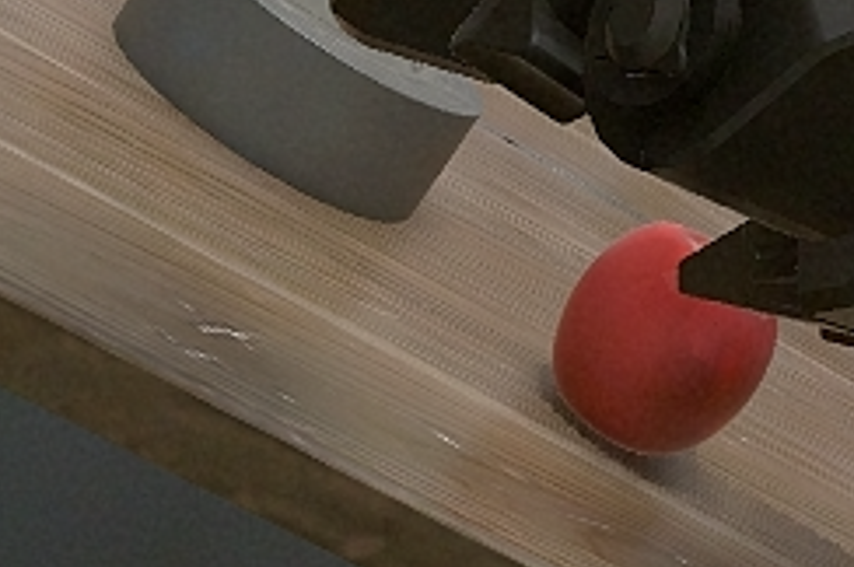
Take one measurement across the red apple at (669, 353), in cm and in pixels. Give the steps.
Actual span: about 7.2 cm
Opposite edges: (586, 269), (734, 418)
Apparent span = sqrt((734 - 586)^2 + (418 - 269)^2) = 210 px
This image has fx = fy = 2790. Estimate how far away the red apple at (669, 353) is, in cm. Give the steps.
Depth = focal length * actual span / apparent span = 2790 * 7.2 / 210 = 95.7 cm
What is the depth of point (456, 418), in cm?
88.1
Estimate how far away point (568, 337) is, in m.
0.951
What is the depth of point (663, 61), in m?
0.573
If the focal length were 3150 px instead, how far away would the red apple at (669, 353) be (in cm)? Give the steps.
Depth = focal length * actual span / apparent span = 3150 * 7.2 / 210 = 108.0 cm
